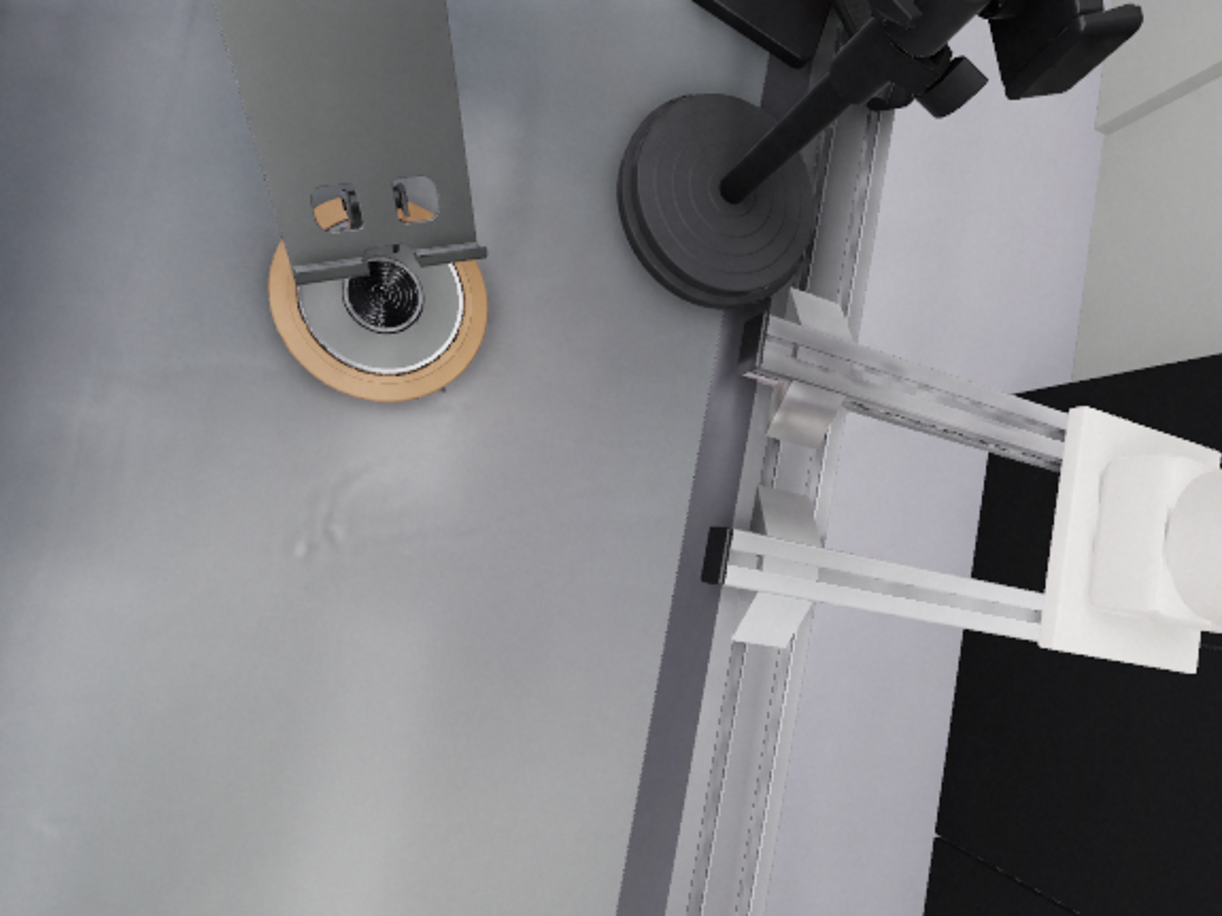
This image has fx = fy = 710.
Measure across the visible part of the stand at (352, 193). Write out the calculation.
Actual size ≈ 6.7 cm
Opposite edges: (274, 206), (467, 175)
Apparent size = √((467 − 274)² + (206 − 175)²) = 195 px
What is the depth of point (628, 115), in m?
0.37
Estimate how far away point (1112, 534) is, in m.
0.43
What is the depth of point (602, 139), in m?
0.37
